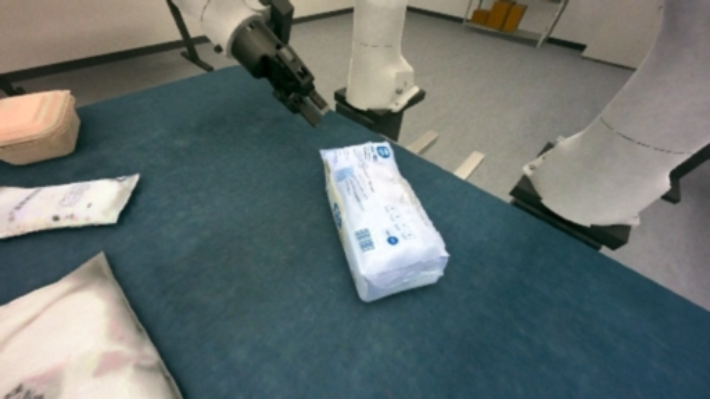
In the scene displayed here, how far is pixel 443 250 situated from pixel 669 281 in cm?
170.7

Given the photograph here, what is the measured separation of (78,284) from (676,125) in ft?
2.455

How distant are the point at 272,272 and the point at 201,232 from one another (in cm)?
14.0

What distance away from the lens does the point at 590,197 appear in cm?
36.5

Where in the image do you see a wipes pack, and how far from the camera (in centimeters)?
[388, 234], 26.6 centimeters

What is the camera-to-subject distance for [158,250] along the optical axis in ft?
1.138

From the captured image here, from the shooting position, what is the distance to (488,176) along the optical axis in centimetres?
159.6

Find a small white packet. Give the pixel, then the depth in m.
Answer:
(103, 201), 0.374 m

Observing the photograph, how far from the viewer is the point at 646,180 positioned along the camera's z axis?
325mm

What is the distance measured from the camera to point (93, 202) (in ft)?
1.201

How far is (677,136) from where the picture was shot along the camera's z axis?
0.916 ft

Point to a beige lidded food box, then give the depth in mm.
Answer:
(38, 147), 435 mm

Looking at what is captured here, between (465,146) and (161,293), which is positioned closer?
(161,293)

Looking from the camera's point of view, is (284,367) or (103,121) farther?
(103,121)

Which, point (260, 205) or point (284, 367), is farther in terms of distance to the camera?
point (260, 205)

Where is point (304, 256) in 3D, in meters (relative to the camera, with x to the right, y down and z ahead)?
(-0.075, 0.085, 0.349)

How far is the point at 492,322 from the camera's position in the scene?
301 millimetres

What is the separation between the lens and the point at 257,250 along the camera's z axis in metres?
0.353

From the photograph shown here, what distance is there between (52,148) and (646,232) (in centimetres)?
242.8

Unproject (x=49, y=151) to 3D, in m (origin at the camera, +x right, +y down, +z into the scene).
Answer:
(-0.585, -0.092, 0.451)
